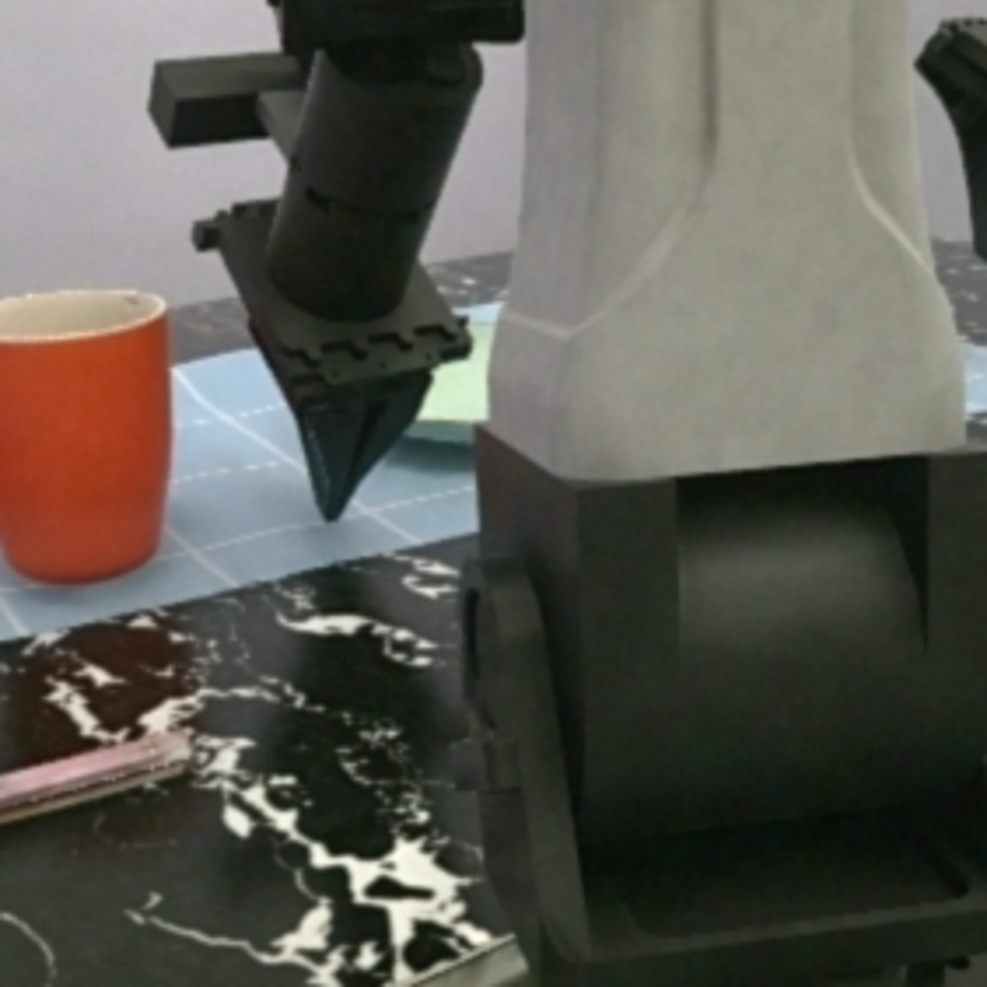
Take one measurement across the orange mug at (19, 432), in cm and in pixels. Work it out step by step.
True size ≈ 11.4 cm
Edges: (19, 297), (19, 576)
Apparent size = 576 − 297 = 279 px
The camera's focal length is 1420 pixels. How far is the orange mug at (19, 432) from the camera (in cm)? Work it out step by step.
Distance from the camera = focal length × true size / apparent size = 1420 × 11.4 / 279 = 58.0 cm
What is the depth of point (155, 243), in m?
1.05
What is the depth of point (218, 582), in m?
0.55
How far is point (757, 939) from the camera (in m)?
0.22
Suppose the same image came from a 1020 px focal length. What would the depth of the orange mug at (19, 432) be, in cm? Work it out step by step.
Distance from the camera = focal length × true size / apparent size = 1020 × 11.4 / 279 = 41.7 cm
